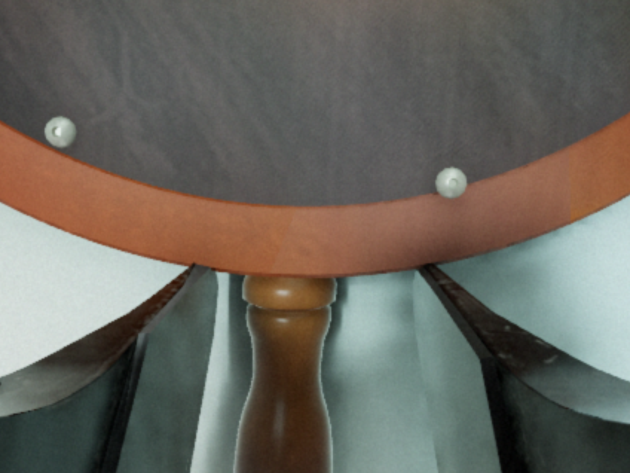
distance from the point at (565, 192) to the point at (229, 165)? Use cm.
Around 8.6 centimeters
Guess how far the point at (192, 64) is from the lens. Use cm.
Around 13.7 centimeters
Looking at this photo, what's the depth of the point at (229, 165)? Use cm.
Around 14.0 centimeters
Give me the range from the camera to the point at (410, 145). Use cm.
Around 13.9 centimeters
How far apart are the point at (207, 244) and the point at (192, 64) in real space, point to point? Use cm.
Around 4.6 centimeters
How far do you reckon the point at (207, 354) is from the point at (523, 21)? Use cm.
Around 11.5 centimeters
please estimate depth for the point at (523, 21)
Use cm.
Around 13.5 centimeters
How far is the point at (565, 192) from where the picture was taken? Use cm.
Around 14.0 centimeters
